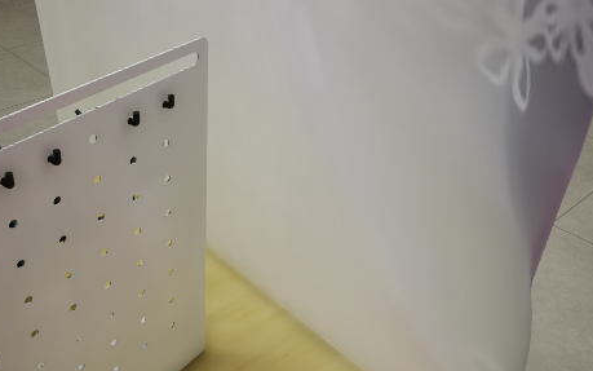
I need the actual distance from pixel <155, 208> to the white pegboard at <128, 349>, not the on-screen one.
[A] 11 centimetres
[B] 7 centimetres
A
How far from the camera would you say the white pegboard at <128, 349> is?
[A] 215 centimetres
[B] 46 centimetres
[C] 99 centimetres
B
From where this photo was taken, how far away is pixel <49, 316>?
[A] 21 centimetres
[B] 38 centimetres
[C] 11 centimetres
B
